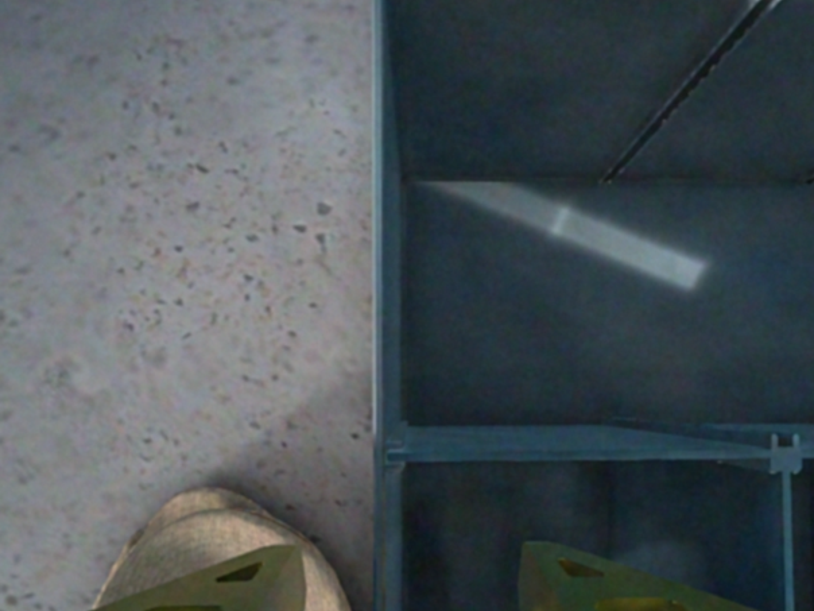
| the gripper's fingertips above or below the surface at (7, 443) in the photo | below |
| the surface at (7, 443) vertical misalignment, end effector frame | 1.6 centimetres down |
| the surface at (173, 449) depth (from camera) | 15.8 centimetres |
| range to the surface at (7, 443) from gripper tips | 13.5 centimetres |
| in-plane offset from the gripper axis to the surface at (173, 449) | 7.0 centimetres to the left, 1.8 centimetres down |
